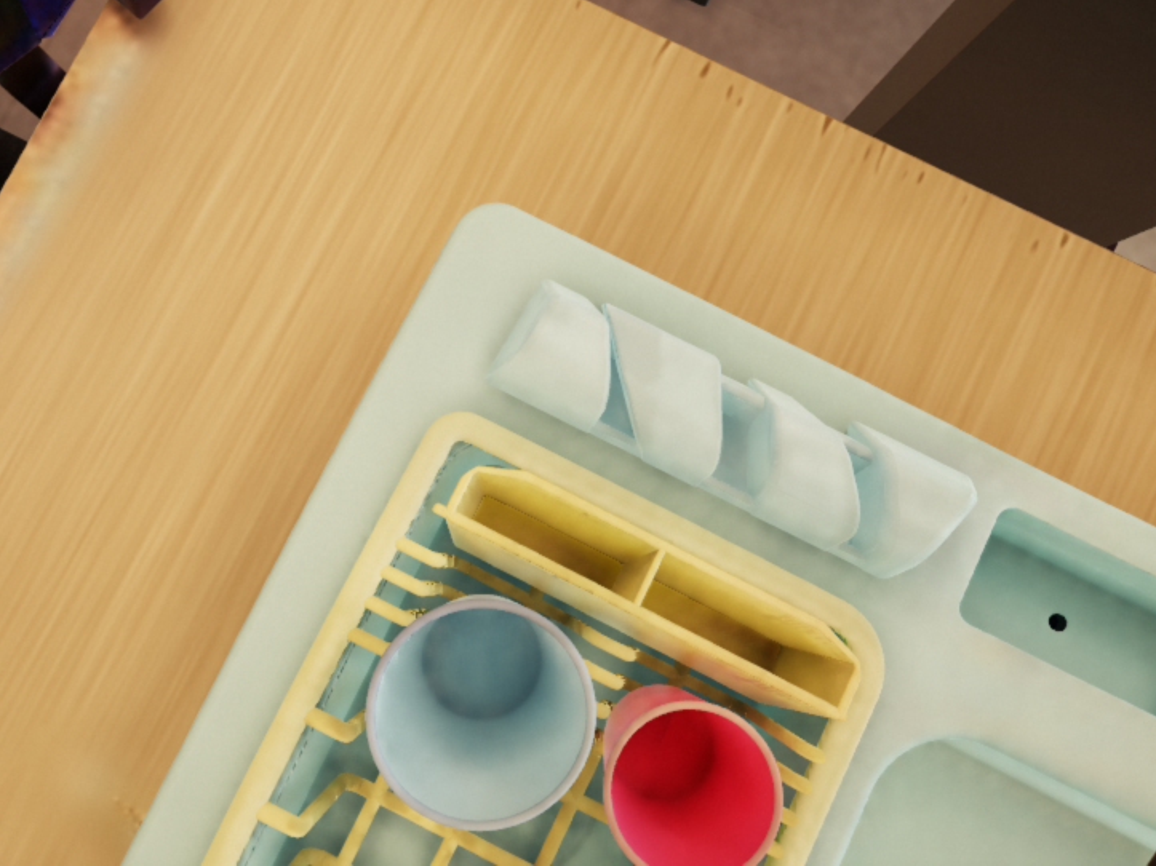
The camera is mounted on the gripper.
Tell me if the light blue cup seen at (499, 703) would slide into a 2.1 cm opening without touching the sides. (Y/N)
N
